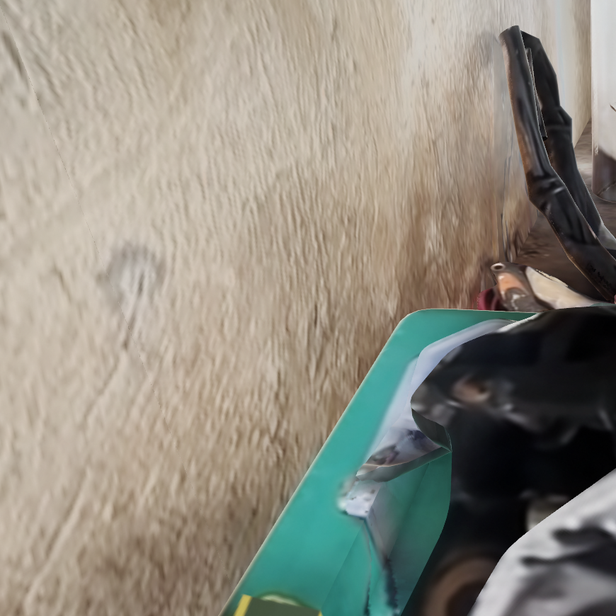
> Please report the distance between the lens and pixel x=536, y=282. (Unit: centimetres)
61
> Please report the distance between the lens and pixel x=604, y=553. (Unit: centimetres)
10
> Please report the distance between the lens and pixel x=355, y=403. (Unit: centimetres)
26
> Please report the distance between the lens and pixel x=529, y=122. (Unit: centimetres)
58
> Please report the distance between the lens and pixel x=382, y=503. (Unit: centimetres)
22
